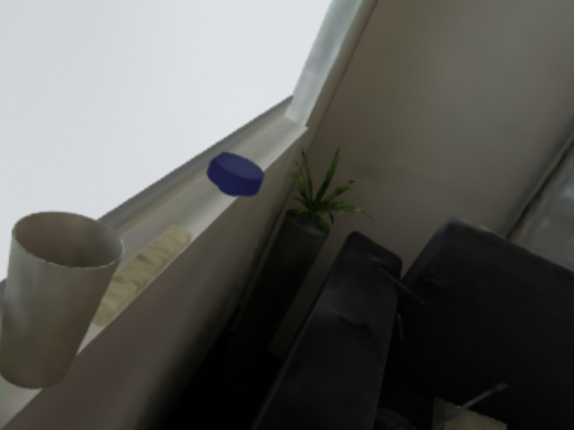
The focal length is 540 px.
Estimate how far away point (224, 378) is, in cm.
159.0
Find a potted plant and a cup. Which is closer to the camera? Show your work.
Potted plant: pixel (259, 315), depth ≈ 146.9 cm
Cup: pixel (45, 315), depth ≈ 33.6 cm
Depths: 33.6 < 146.9
Closer: cup
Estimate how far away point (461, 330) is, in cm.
114.8
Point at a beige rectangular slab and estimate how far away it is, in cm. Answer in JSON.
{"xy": [171, 242], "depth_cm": 56.6}
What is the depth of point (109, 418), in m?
0.668
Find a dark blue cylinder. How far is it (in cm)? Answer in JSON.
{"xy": [242, 176], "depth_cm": 72.0}
